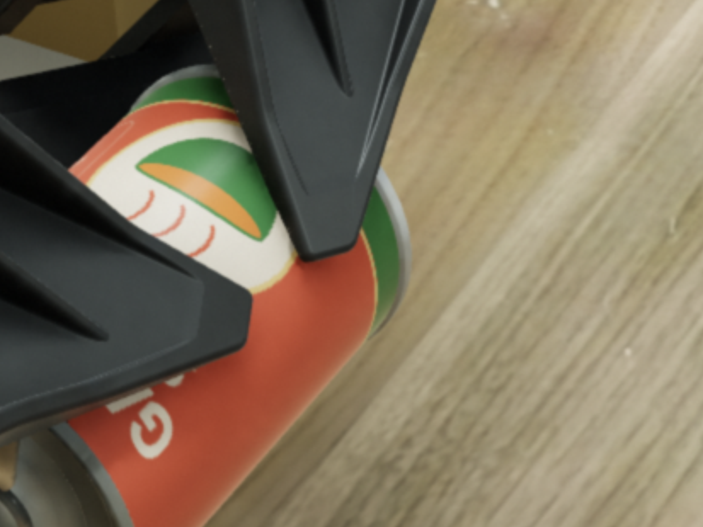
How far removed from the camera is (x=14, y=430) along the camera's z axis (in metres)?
0.539

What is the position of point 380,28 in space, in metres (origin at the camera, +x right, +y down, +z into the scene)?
(0.006, -0.046, 0.633)

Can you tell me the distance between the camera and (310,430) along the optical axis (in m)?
0.798

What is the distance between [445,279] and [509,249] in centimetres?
2.1

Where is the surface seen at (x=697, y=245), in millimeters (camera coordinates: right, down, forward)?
(91, -5, 847)

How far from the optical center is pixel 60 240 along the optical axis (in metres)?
0.569

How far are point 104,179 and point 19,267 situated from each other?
0.193 ft

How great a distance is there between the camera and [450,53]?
913 millimetres

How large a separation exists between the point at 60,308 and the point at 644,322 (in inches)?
11.59

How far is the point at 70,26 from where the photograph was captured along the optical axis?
234.0 centimetres

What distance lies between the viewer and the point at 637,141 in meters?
0.880

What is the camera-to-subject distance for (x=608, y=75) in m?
0.903

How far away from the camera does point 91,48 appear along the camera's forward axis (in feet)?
7.690

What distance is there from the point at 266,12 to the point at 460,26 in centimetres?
30.9

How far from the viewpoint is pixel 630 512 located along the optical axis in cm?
77.3

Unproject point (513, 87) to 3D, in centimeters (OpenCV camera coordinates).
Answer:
(4.5, -4.9, 90.0)

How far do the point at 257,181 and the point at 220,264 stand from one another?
22 mm

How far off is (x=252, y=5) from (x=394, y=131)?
28.4cm
